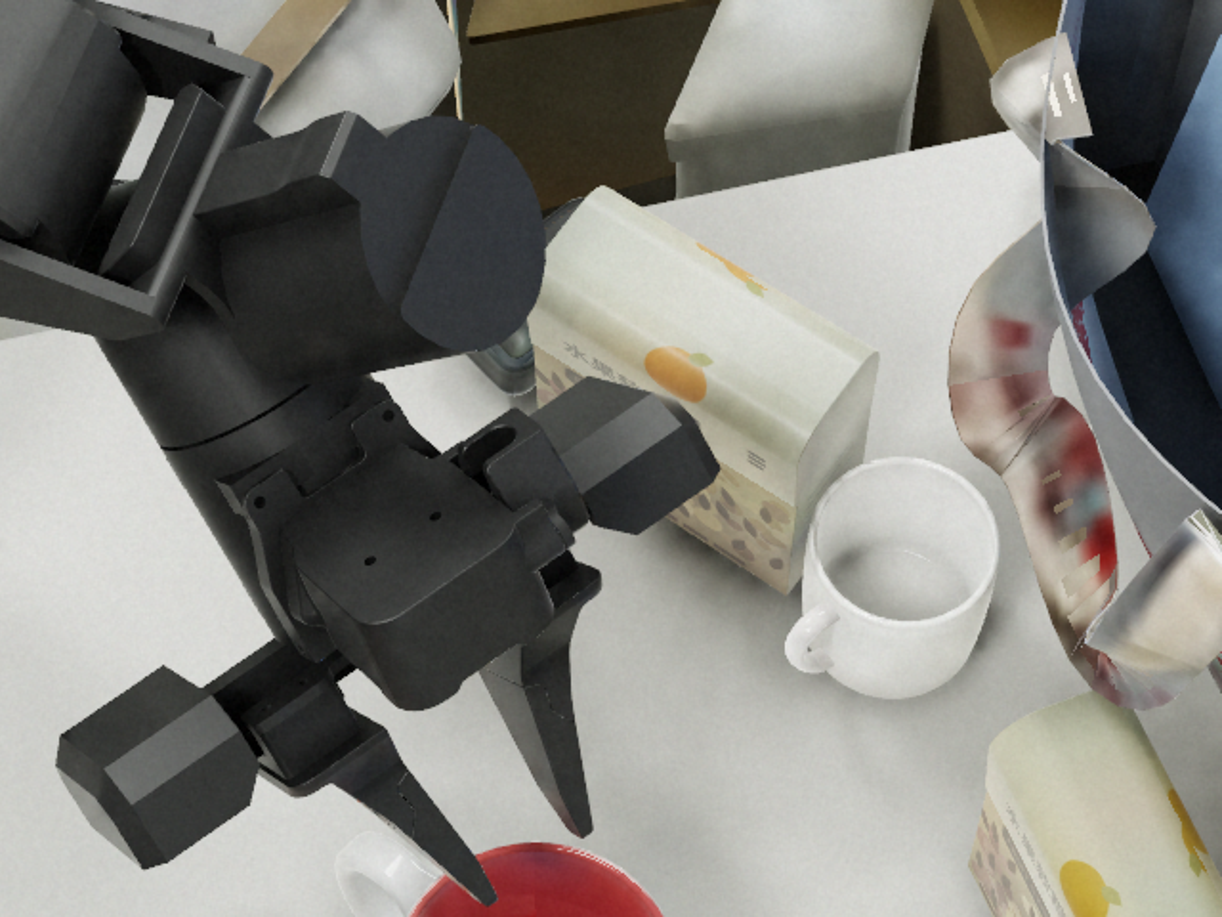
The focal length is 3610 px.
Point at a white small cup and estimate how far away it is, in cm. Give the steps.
Position in the image: (928, 547)
Endpoints: (872, 696), (922, 458)
Size in pixels = √((922 − 872)² + (696 − 458)²) = 243 px
Real size ≈ 7.9 cm
Depth = focal length × real size / size in pixels = 3610 × 7.9 / 243 = 117.4 cm
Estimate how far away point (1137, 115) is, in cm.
121.2
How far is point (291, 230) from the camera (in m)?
0.857
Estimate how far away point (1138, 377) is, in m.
1.195
